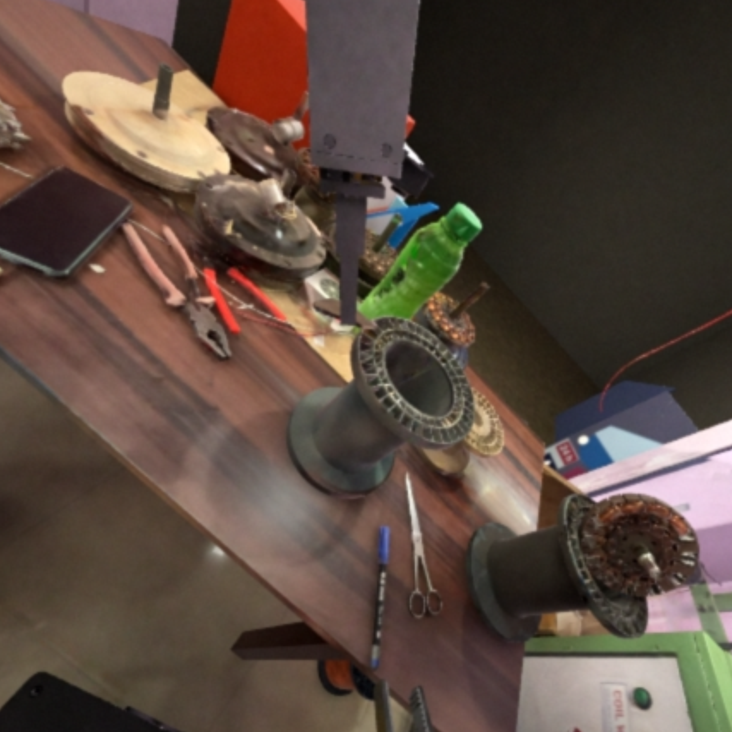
The distance from the dark brown fan motor located at (268, 228) to the cream fan motor located at (179, 156) is 15.4 cm.
Seen from the camera, the cream fan motor located at (179, 156) lies at a depth of 53.4 cm.
The camera depth at the surface at (602, 681) is 56.0 cm.
The 3D distance between the brown motor stator located at (638, 525) and the black phone located at (40, 232) comes to 72.4 cm.
Along the camera's viewing axis, the brown motor stator located at (638, 525) is 31.9 cm out.
